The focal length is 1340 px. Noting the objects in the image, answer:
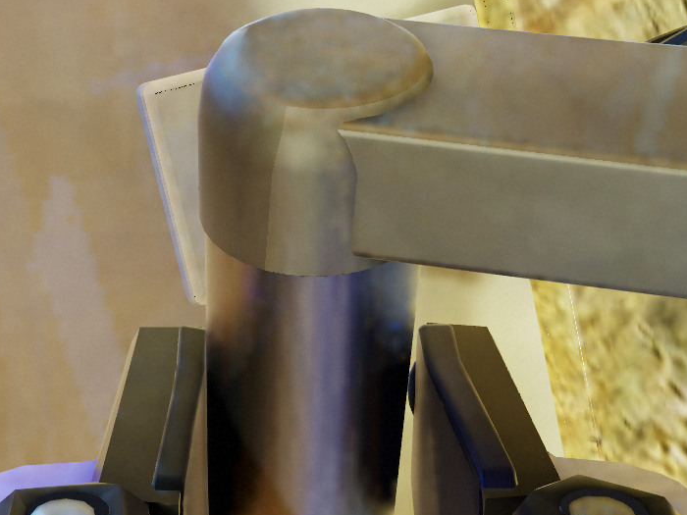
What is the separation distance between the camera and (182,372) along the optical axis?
0.12 m

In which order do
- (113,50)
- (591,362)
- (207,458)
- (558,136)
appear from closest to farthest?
1. (558,136)
2. (207,458)
3. (113,50)
4. (591,362)

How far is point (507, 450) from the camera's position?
10.8cm

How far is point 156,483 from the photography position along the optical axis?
10.1 centimetres

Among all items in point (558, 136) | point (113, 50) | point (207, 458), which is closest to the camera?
point (558, 136)

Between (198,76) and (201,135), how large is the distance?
0.29 metres

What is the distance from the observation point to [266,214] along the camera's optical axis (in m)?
0.11

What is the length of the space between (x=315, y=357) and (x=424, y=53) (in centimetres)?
2.7

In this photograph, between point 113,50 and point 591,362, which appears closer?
point 113,50

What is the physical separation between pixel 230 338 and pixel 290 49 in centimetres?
2.6

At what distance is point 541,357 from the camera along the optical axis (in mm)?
467

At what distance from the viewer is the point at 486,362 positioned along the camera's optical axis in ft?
0.41

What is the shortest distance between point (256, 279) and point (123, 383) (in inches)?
0.75

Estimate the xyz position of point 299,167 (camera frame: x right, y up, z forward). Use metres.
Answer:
(-0.003, 0.007, 0.103)

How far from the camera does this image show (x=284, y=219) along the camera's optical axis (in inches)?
4.16

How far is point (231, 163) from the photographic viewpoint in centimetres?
10.5

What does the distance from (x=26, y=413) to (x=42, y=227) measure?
53mm

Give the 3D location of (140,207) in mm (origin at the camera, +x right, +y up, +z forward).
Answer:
(-59, 15, 390)

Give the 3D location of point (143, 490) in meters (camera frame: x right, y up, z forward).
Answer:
(-0.015, -0.018, 0.101)

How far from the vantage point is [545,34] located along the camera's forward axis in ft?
0.38

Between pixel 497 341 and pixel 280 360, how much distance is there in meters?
0.35

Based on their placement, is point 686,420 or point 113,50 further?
point 686,420

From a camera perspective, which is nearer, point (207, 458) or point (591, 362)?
point (207, 458)
